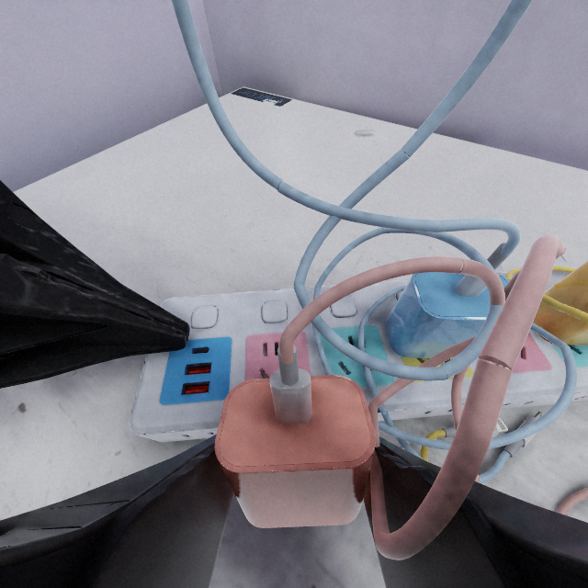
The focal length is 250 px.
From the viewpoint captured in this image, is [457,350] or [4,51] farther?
[4,51]

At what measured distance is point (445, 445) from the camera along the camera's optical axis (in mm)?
101

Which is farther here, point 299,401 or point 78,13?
point 78,13

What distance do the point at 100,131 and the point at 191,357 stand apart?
0.450 metres

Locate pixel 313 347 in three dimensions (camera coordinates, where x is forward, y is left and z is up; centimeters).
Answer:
(14.0, -1.1, -3.0)

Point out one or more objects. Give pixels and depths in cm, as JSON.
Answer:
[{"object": "pink cable", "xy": [478, 428], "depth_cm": 2.7}, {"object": "yellow cable", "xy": [557, 306], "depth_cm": 10.5}, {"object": "blue cable", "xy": [509, 15], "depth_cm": 4.4}]

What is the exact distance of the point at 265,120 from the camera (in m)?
0.384

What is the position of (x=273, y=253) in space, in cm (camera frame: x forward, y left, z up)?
(22.5, 1.8, 3.6)

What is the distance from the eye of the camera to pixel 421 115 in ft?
1.187

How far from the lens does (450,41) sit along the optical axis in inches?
11.76

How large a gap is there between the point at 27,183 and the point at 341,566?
0.528m

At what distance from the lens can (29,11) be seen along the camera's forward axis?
28.8cm

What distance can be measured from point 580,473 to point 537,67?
1.269 feet

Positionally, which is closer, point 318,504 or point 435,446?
point 318,504

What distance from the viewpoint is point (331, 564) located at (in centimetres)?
11.4

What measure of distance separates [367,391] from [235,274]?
13.7 cm

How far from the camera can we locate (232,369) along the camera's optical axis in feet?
0.440

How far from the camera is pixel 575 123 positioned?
0.287m
